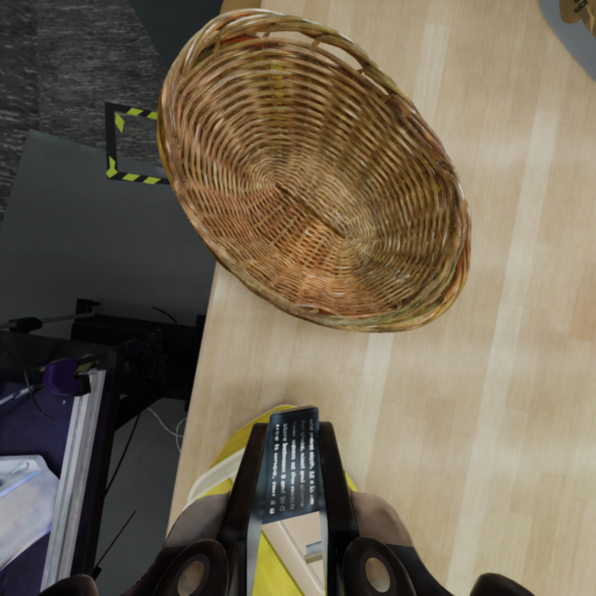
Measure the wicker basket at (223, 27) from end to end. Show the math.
Actual size ~ 23.0 cm
Edge pixels: (188, 40), (428, 303)
Apparent size = sqrt((428 - 188)**2 + (303 - 40)**2) = 356 px
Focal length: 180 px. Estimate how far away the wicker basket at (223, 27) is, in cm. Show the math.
Depth = focal length * actual size / apparent size = 180 * 23.0 / 356 = 11.6 cm
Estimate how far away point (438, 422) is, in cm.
18.9
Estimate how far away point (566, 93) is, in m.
0.186
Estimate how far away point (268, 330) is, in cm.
18.9
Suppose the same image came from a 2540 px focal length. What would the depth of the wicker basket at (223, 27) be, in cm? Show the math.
Depth = focal length * actual size / apparent size = 2540 * 23.0 / 356 = 164.1 cm
